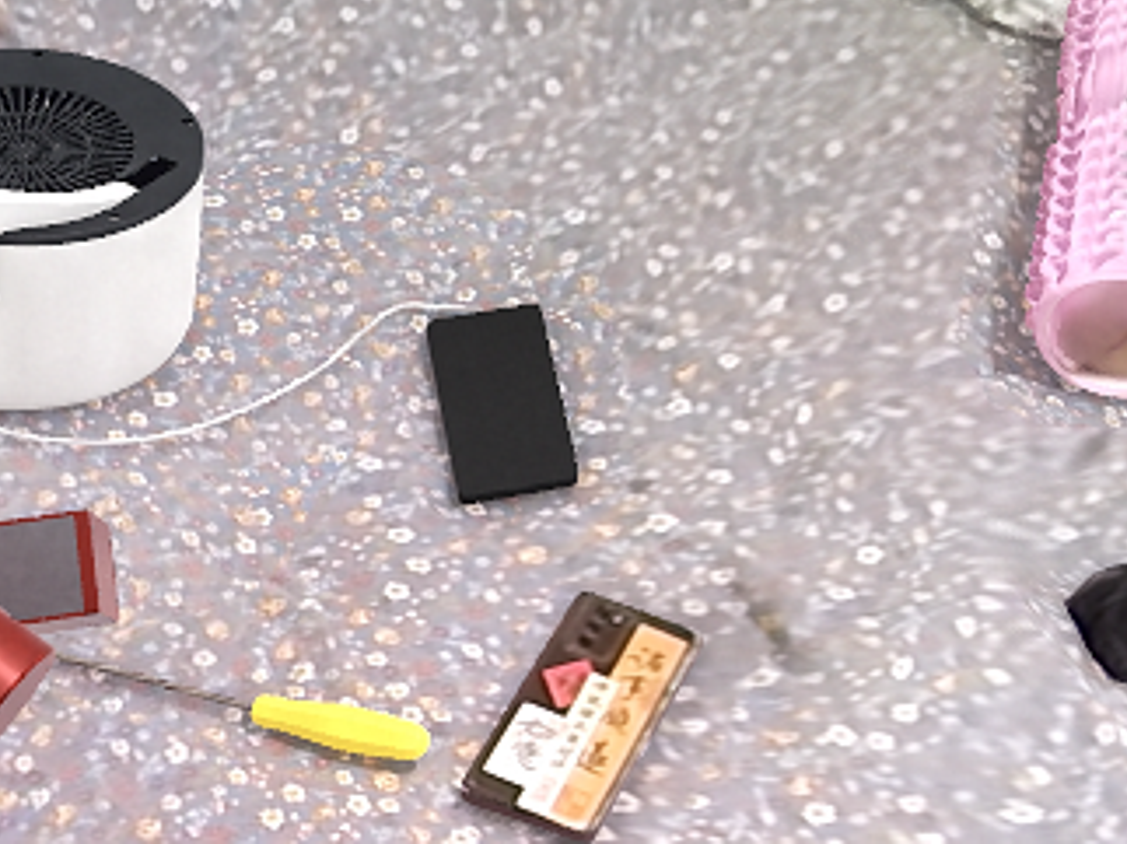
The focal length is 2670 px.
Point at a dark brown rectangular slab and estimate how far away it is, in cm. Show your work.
Pixel: (565, 716)
Edges: (521, 682), (643, 751)
Span in the image = √((643 - 521)² + (751 - 682)²) = 140 px
Real span ≈ 7.6 cm
Distance = focal length · real span / span in the image = 2670 · 7.6 / 140 = 144.9 cm
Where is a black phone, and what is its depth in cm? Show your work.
Pixel: (491, 362)
Edges: (441, 415), (559, 391)
Span in the image = √((559 - 441)² + (415 - 391)²) = 120 px
Real span ≈ 7.3 cm
Distance = focal length · real span / span in the image = 2670 · 7.3 / 120 = 162.4 cm
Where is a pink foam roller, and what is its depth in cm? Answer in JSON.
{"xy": [1125, 190], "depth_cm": 164.6}
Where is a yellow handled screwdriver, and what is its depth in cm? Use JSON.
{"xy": [393, 740], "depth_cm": 134.2}
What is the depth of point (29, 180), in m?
1.526
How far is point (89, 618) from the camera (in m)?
1.091
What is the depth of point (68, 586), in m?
1.076
